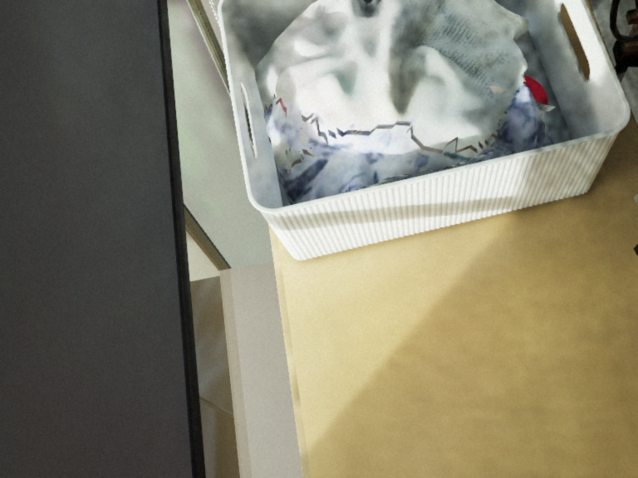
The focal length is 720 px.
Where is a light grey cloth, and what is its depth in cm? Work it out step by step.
Position in the image: (388, 43)
Edges: (260, 95), (522, 54)
Apparent span = √((522 - 260)² + (95 - 54)²) = 265 px
True span ≈ 30.0 cm
Distance = focal length · true span / apparent span = 720 · 30.0 / 265 = 81.5 cm
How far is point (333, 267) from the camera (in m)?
0.844
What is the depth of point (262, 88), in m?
0.848
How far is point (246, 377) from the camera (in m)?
1.547
